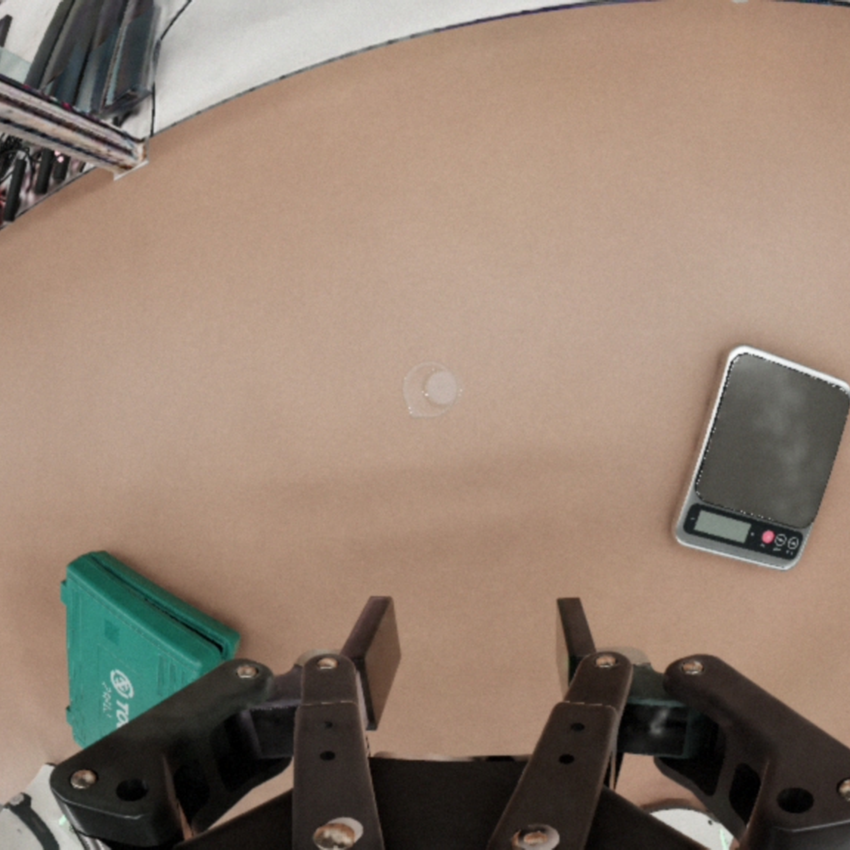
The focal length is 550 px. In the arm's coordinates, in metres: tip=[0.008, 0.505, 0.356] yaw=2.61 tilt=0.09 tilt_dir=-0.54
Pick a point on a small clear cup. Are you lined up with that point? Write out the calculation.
Small clear cup: pixel (421, 399)
Going straight down, the gripper lands at: (526, 452)
Offset right in the picture: about -0.097 m
Offset up in the picture: about 0.055 m
Picture right, in the arm's axes = (cos(yaw), sin(yaw)) = (cos(2.61), sin(2.61)) = (-0.862, 0.507)
Picture up, in the arm's axes = (-sin(yaw), cos(yaw)) = (-0.507, -0.862)
Move = offset right * picture right + offset up * picture up = -0.097 * (-0.862, 0.507) + 0.055 * (-0.507, -0.862) = (0.056, -0.097) m
Target = tip + move = (0.008, 0.505) + (0.056, -0.097) = (0.064, 0.408) m
Length of the move = sqrt(0.056^2 + (-0.097)^2) = 0.112 m
Lined up (within 0.02 m)? 0.112 >= 0.02, so no
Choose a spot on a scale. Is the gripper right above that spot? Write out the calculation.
Scale: pixel (738, 486)
Going straight down, the gripper lands at: (526, 452)
Offset right in the picture: about 0.203 m
Offset up in the picture: about -0.034 m
Picture right, in the arm's axes = (cos(yaw), sin(yaw)) = (cos(2.61), sin(2.61)) = (-0.862, 0.507)
Picture up, in the arm's axes = (-sin(yaw), cos(yaw)) = (-0.507, -0.862)
Move = offset right * picture right + offset up * picture up = 0.203 * (-0.862, 0.507) + (-0.034) * (-0.507, -0.862) = (-0.158, 0.132) m
Target = tip + move = (0.008, 0.505) + (-0.158, 0.132) = (-0.150, 0.637) m
Length of the move = sqrt((-0.158)^2 + 0.132^2) = 0.206 m
Lined up (within 0.02 m)? 0.206 >= 0.02, so no
